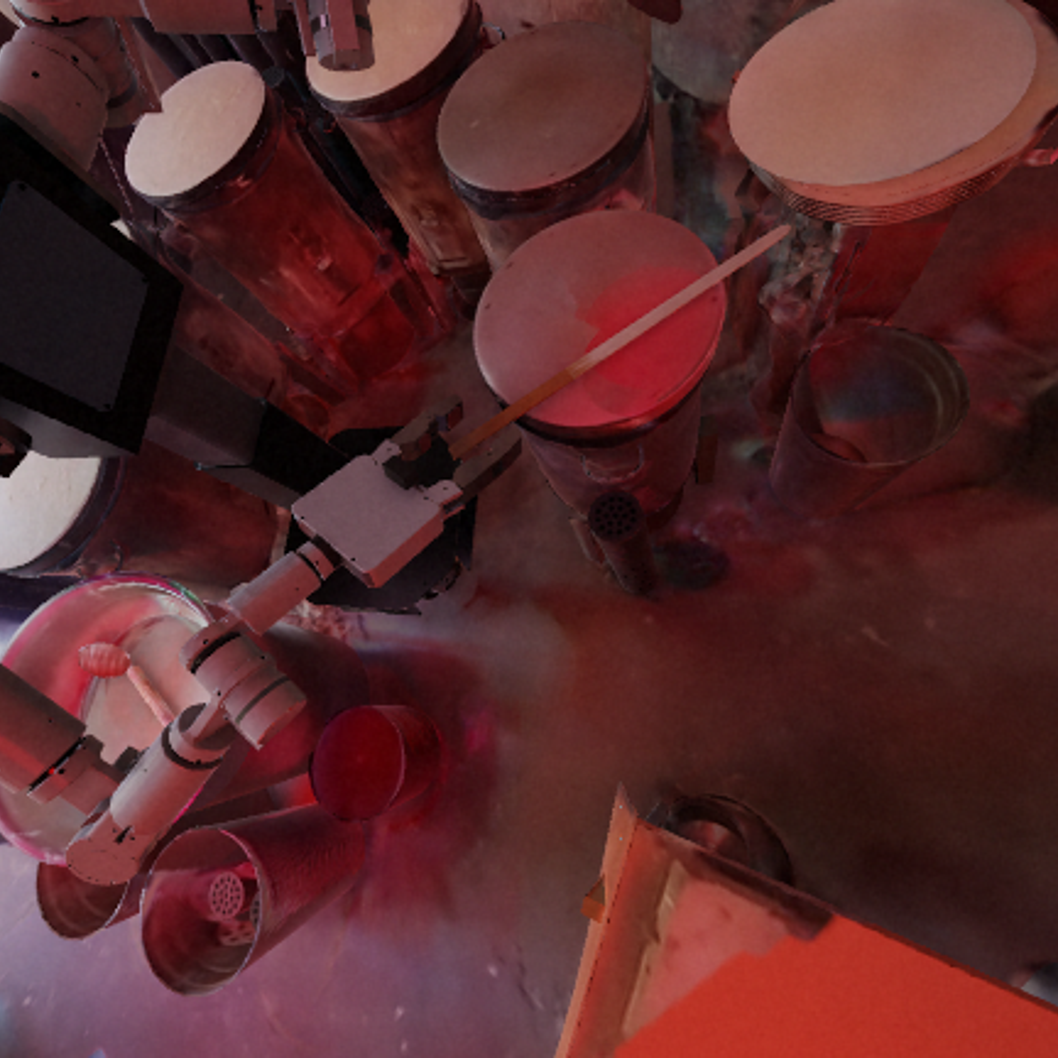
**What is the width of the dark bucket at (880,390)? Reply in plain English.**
Edge to edge, the dark bucket at (880,390) spans 30.0 cm.

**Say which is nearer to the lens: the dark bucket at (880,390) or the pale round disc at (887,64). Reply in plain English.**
Of the dark bucket at (880,390) and the pale round disc at (887,64), the camera is closer to the pale round disc.

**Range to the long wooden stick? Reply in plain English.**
The range from the camera to the long wooden stick is 84.2 cm.

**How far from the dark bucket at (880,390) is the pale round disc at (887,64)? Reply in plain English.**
The actual distance between the pale round disc at (887,64) and the dark bucket at (880,390) is close to 63.3 cm.

